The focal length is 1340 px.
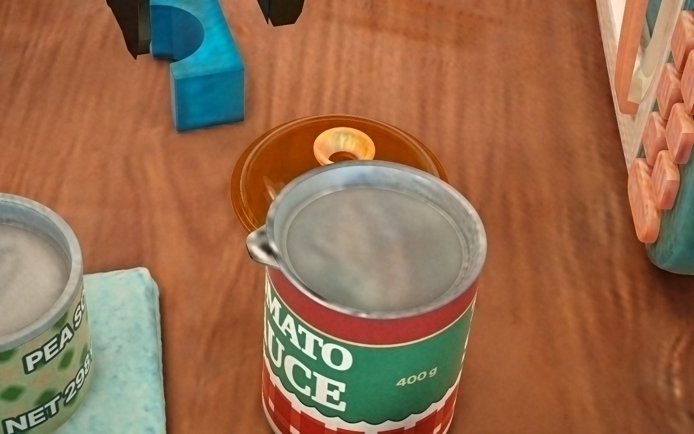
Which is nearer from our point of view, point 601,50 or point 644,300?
point 644,300

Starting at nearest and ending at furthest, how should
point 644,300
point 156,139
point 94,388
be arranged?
point 94,388
point 644,300
point 156,139

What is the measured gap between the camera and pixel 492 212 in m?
0.54

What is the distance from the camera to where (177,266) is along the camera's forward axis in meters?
0.51

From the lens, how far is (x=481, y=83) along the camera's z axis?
591mm

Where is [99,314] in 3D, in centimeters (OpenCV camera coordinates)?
(-8.8, 3.5, 47.7)

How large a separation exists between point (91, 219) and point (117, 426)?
0.10 metres

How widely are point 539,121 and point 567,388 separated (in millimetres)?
142

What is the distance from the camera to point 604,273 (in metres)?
0.52

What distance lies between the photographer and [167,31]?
0.58 meters

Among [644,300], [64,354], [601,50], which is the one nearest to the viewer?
[64,354]

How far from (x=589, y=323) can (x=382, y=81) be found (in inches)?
6.02

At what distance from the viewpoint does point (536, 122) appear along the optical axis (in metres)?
0.57

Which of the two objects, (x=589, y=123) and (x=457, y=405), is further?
(x=589, y=123)

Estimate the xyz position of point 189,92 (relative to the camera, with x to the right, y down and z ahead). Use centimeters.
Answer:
(-6.4, -5.1, 54.3)

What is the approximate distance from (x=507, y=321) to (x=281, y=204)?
0.399 ft

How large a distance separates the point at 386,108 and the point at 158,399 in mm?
182

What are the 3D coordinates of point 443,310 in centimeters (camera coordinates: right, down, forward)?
(2.8, 2.8, 39.4)

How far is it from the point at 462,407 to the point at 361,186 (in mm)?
92

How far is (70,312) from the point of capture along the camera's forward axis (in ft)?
1.37

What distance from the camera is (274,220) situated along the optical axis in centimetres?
41.0

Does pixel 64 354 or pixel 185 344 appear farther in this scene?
pixel 185 344

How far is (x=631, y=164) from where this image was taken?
51.5 cm
